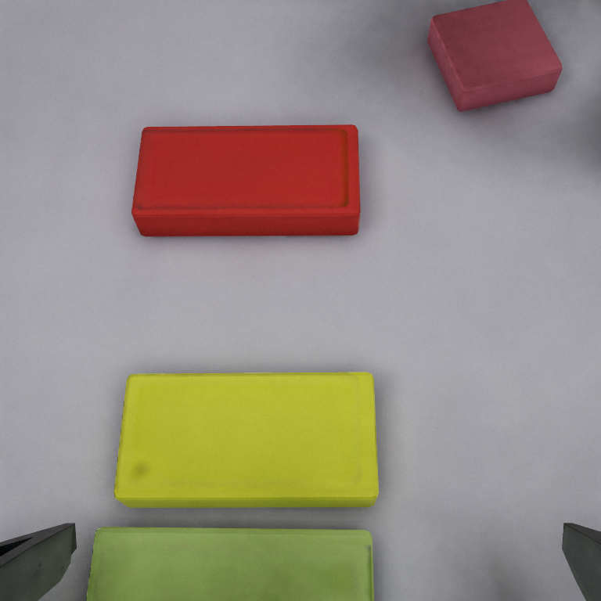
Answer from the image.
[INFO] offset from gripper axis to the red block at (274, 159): left: 1.2 cm, up: 6.1 cm
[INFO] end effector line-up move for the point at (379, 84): right: 1.9 cm, up: 8.5 cm
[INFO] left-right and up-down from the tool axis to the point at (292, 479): left: 0.6 cm, down: 1.1 cm
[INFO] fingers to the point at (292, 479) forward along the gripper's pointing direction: 4.6 cm
